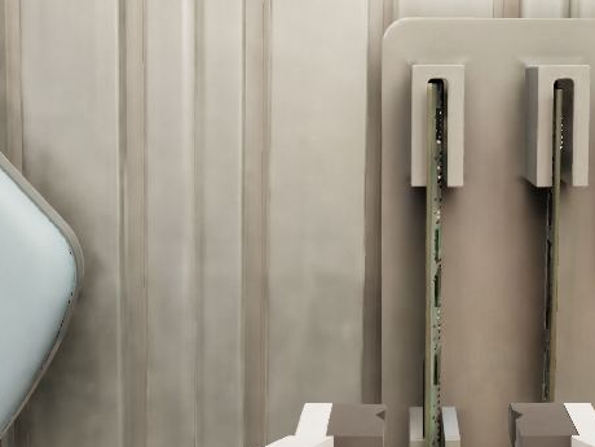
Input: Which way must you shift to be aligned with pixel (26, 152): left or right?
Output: Left
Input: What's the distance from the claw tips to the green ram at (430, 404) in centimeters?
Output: Around 8.9cm
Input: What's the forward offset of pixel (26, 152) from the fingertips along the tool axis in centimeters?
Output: Around 12.1cm
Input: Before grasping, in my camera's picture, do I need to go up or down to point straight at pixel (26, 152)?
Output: Up
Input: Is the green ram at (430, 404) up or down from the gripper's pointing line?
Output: Down
